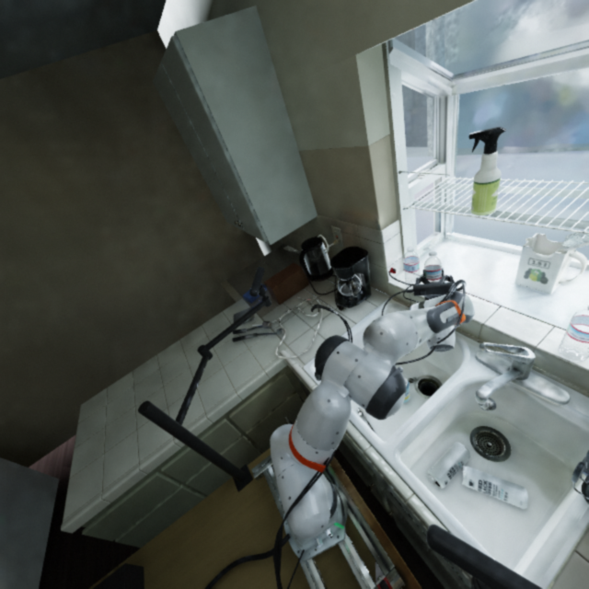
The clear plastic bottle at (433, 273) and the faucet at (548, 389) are 486 millimetres apart.
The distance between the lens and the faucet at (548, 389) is 777 millimetres.
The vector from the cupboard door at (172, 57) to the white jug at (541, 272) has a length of 1543 millimetres.
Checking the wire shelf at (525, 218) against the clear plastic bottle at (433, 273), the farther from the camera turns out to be the clear plastic bottle.
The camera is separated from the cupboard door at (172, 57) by 959 millimetres.
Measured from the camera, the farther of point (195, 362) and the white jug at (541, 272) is point (195, 362).
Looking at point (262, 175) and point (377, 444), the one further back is point (262, 175).
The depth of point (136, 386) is 1414 millimetres.
